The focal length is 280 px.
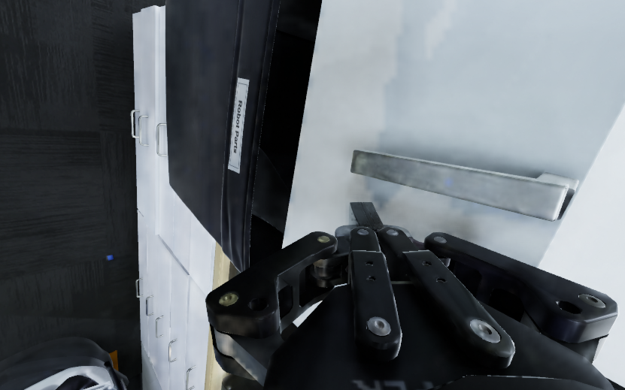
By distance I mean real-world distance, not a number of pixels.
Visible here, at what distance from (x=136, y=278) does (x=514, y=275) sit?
1.740 meters

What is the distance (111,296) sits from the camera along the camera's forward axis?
4.546 feet

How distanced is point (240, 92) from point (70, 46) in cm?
117.2

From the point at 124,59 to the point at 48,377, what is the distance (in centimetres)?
131.8

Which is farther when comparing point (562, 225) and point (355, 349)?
point (562, 225)

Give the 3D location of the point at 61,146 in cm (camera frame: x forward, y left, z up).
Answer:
(105.9, 98.2, 18.8)

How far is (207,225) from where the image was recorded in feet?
1.257

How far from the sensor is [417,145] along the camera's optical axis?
15.7 cm

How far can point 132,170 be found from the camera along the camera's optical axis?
4.152 feet

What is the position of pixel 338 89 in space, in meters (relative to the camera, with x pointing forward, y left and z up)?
(0.190, -0.017, 0.071)

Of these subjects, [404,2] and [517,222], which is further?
[404,2]

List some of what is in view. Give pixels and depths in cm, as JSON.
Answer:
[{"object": "counter drawer", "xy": [147, 60], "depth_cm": 90.6}]

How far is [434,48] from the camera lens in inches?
5.76

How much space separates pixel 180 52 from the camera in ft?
1.336

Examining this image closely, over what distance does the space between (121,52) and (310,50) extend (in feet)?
3.057

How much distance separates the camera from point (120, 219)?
1296 millimetres

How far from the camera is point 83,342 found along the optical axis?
4.278ft

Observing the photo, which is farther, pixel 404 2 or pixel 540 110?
pixel 404 2
